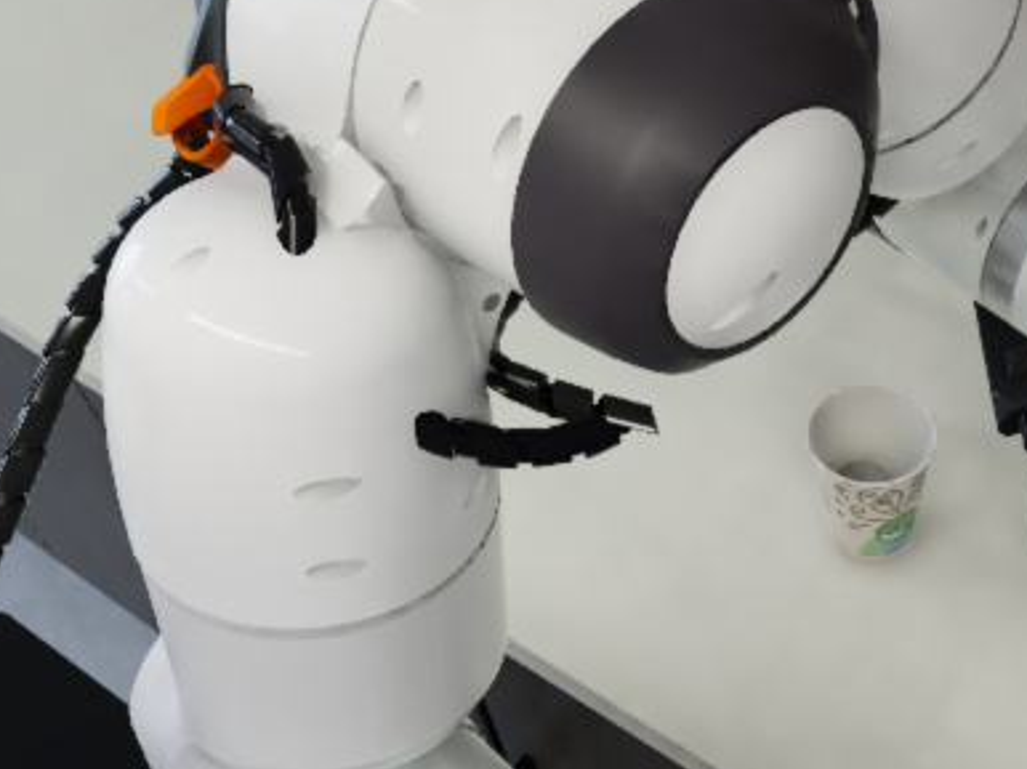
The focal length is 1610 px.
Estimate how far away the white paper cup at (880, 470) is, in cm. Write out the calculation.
Actual size ≈ 12.7 cm
Opposite edges: (858, 383), (902, 552)
Size in pixels = √((902 − 858)² + (552 − 383)²) = 175 px
Depth = focal length × actual size ÷ size in pixels = 1610 × 12.7 ÷ 175 = 116.8 cm
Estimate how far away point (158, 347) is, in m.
0.404
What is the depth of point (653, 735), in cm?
108.5
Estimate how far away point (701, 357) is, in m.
0.410
